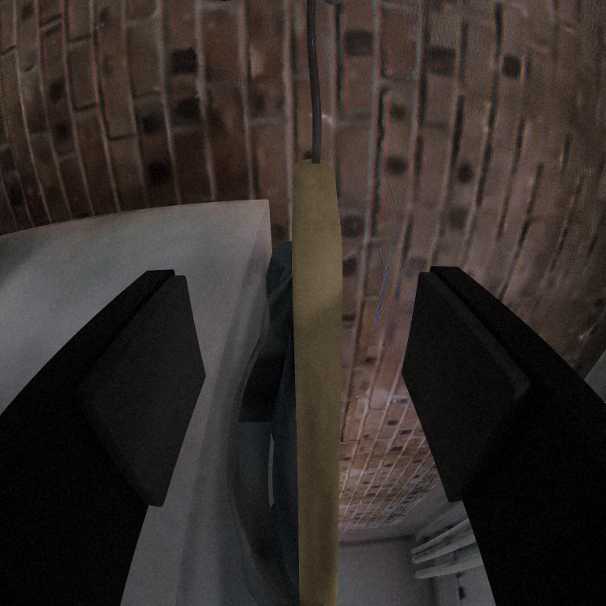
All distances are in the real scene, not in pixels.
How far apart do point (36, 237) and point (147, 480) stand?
51.9 cm

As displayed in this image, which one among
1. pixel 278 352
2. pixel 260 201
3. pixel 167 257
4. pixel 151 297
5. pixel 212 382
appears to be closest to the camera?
pixel 151 297

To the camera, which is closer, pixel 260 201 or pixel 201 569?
pixel 201 569

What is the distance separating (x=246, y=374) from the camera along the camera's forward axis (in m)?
0.188

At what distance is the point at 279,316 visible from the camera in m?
0.277

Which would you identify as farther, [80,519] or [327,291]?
[327,291]

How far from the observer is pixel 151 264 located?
26.1cm

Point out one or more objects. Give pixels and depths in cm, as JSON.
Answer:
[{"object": "hanging blue-grey garment", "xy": [299, 301], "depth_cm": 7.9}]

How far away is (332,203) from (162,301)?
5.3 centimetres

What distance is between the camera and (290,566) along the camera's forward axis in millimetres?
110

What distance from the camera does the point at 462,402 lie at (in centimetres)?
4.1

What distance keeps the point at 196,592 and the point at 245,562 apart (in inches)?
1.18

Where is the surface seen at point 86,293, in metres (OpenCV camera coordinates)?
(-0.189, -0.009, 0.228)

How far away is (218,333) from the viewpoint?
7.44 inches

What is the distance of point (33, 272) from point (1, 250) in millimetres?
199

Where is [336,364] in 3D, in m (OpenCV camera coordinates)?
(0.009, 0.016, 0.082)

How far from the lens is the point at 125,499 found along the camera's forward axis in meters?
0.035

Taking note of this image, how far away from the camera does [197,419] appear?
0.139 metres
